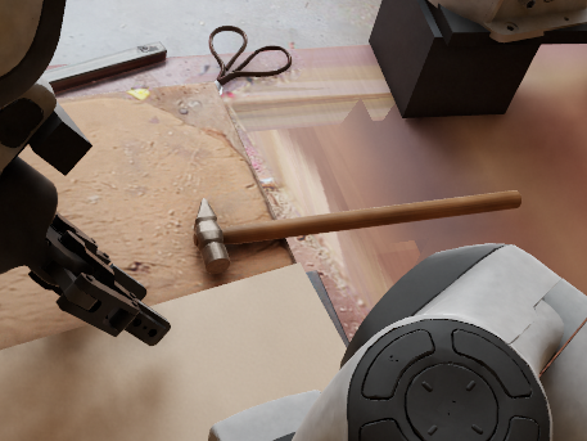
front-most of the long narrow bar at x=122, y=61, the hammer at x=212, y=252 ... The hammer.
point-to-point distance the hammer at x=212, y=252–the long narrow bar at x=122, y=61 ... 0.397 meters.
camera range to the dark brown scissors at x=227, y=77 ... 1.075 meters.
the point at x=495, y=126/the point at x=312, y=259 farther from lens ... The point at x=495, y=126.
